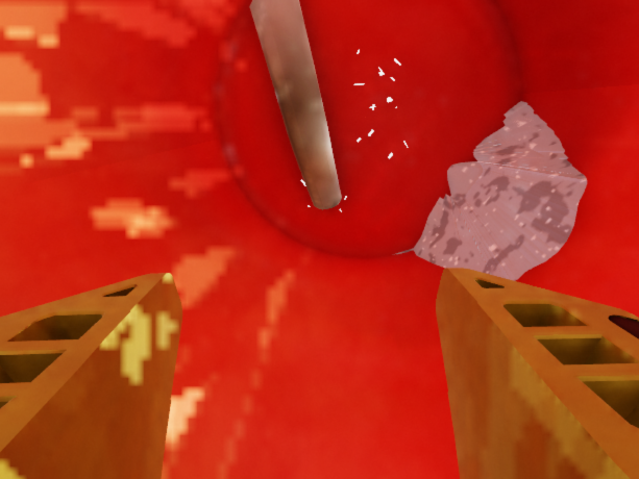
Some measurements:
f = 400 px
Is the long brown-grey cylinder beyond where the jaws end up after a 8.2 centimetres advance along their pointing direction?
yes
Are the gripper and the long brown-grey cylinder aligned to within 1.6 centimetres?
no
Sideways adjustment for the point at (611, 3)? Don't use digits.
right by fourteen centimetres
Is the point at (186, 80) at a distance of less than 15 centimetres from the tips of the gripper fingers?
no
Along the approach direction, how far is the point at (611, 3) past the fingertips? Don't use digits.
fourteen centimetres
